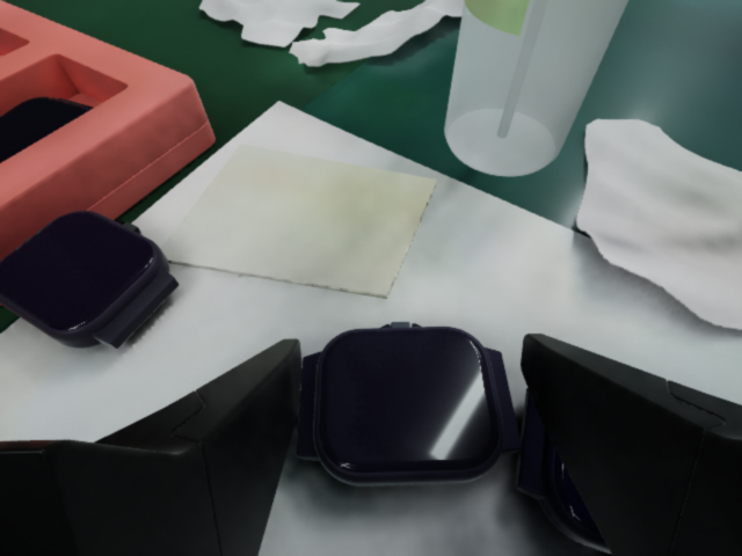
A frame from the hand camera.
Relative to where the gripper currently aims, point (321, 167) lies 3.1 cm left and 4.2 cm up.
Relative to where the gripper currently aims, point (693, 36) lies 19.4 cm right and 11.6 cm up.
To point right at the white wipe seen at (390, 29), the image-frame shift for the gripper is up.
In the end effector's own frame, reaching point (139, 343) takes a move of 8.9 cm left, 1.2 cm down and 3.2 cm forward.
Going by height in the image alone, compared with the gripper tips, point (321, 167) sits higher.
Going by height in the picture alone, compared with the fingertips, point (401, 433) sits lower.
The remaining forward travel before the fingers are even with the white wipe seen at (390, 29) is 20.5 cm.
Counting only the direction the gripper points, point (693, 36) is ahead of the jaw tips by 19.4 cm.
